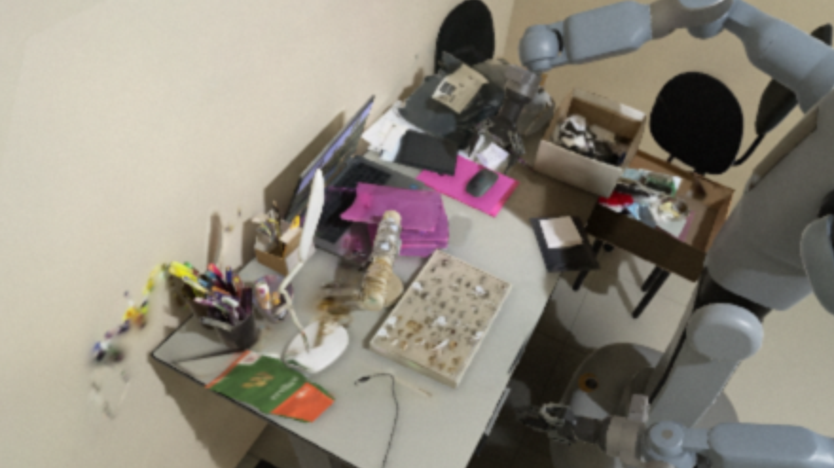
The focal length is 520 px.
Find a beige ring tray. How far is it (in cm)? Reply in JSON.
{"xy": [440, 292], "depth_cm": 111.2}
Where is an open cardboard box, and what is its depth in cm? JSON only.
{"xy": [594, 110], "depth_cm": 154.9}
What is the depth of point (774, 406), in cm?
199.1
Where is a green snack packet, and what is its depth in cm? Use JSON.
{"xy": [251, 383], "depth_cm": 94.7}
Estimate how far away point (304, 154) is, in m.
1.22
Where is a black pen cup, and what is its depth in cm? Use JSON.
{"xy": [220, 315], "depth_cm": 99.2}
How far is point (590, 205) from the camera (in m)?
1.39
